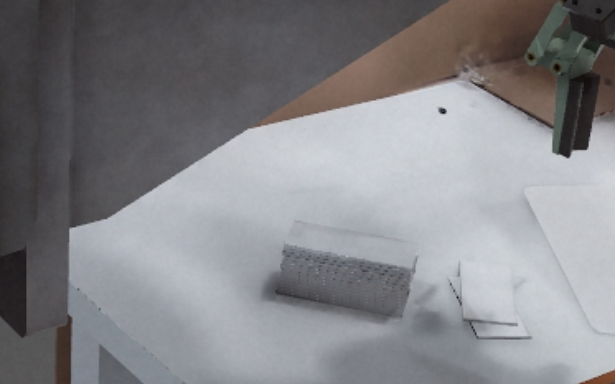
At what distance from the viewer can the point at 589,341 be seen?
3.419 ft

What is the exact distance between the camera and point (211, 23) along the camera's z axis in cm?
42.4

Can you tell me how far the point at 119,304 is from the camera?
104.0 cm

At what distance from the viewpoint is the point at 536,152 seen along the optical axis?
128.2cm

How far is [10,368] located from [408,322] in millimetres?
1324

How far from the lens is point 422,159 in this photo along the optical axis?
1255 millimetres

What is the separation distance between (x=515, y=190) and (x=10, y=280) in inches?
32.73

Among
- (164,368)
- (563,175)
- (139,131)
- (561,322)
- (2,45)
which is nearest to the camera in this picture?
(2,45)

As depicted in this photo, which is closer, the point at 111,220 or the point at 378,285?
the point at 378,285

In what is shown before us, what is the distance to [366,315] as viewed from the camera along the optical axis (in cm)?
105.0

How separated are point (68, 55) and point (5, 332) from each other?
200.7 centimetres

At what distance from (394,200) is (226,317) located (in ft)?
0.678

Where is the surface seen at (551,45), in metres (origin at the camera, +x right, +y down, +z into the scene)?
(0.147, -0.088, 0.993)

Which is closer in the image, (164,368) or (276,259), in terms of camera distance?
(164,368)

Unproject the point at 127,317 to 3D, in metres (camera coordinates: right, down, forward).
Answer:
(-0.111, 0.077, 1.028)

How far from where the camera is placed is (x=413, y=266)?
1.039 metres

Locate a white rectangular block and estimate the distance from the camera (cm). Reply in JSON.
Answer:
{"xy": [304, 234], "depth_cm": 106.2}

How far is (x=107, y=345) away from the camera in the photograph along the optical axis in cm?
103.6
